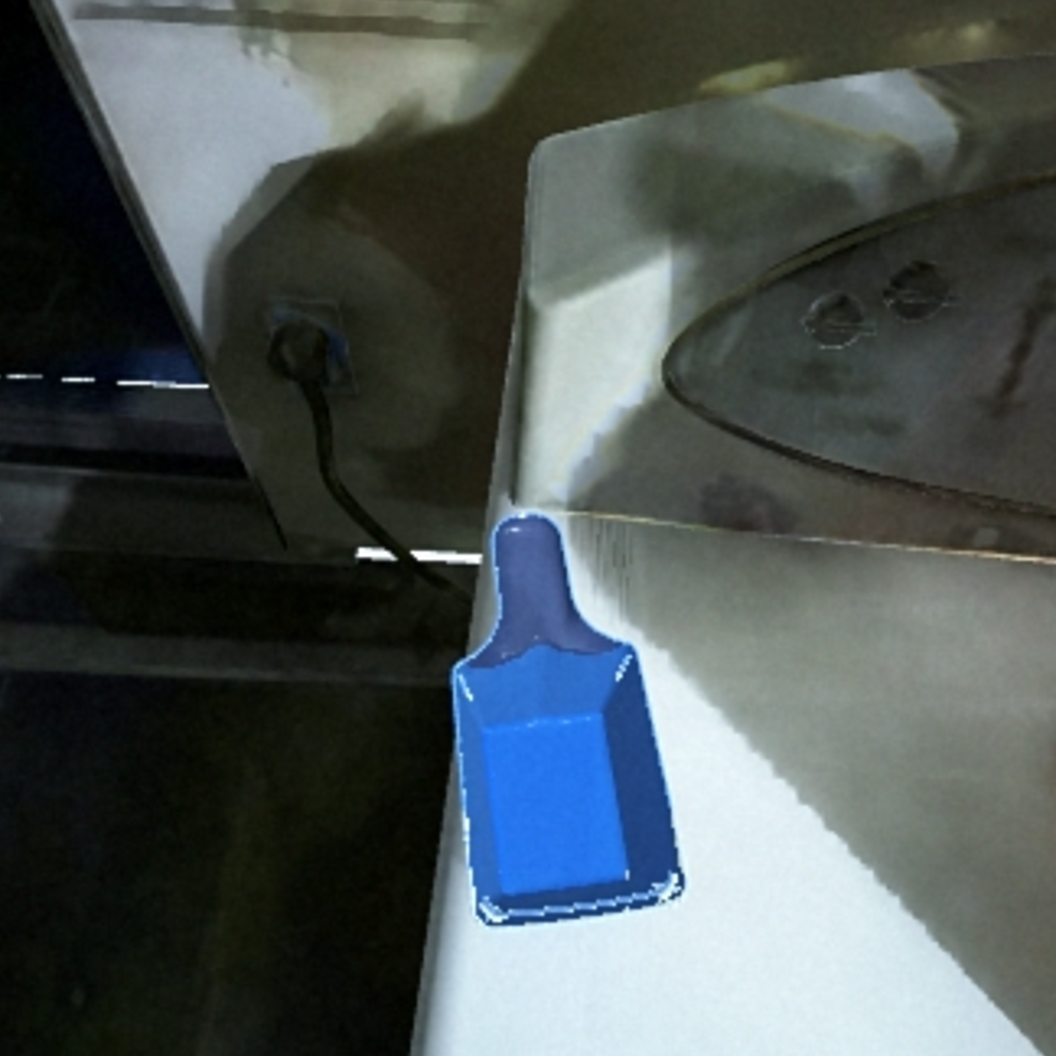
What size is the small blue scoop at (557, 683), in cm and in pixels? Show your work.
Real span ≈ 12.5 cm
Endpoints: (540, 515), (581, 921)
Span in the image = √((581 − 540)² + (921 − 515)²) = 408 px
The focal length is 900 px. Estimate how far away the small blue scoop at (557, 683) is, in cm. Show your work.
Distance from the camera = focal length × real span ÷ span in the image = 900 × 12.5 ÷ 408 = 27.6 cm
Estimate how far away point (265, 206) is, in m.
0.715
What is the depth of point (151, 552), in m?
1.276
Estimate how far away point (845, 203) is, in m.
0.294
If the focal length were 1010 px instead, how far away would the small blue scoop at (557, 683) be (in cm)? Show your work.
Distance from the camera = focal length × real span ÷ span in the image = 1010 × 12.5 ÷ 408 = 30.9 cm
